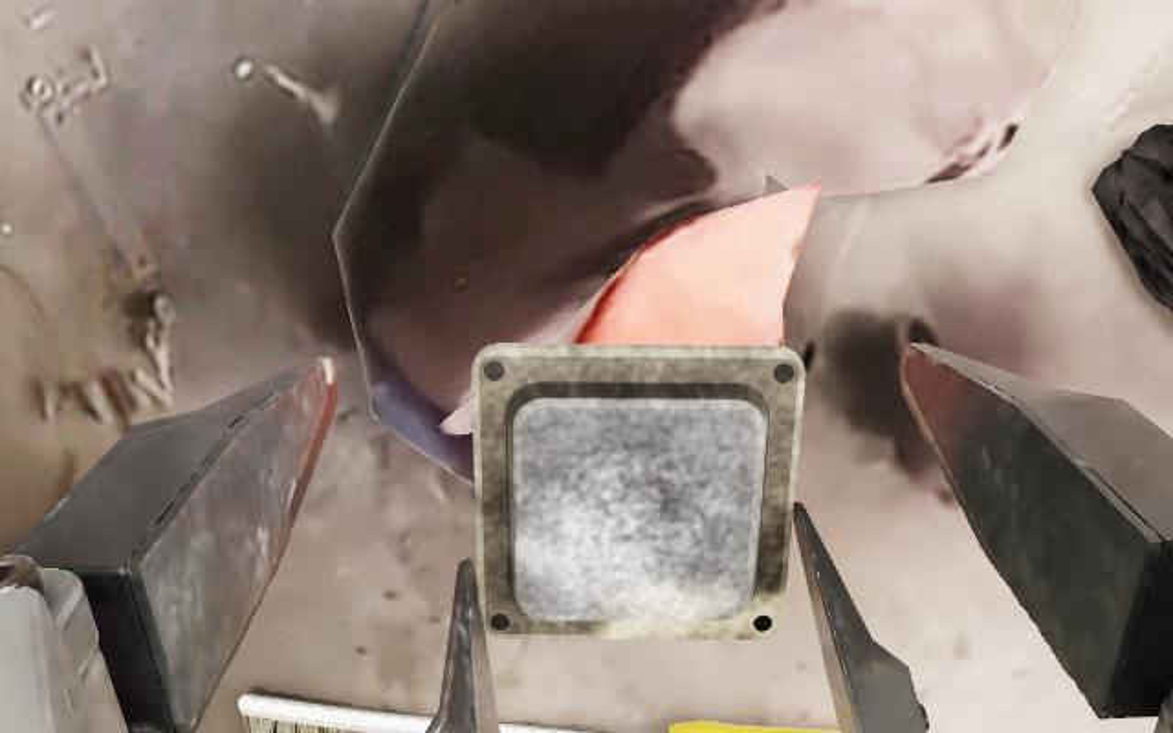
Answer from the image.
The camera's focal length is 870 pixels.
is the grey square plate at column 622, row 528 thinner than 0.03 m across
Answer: No.
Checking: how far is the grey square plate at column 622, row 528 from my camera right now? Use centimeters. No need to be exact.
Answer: 17
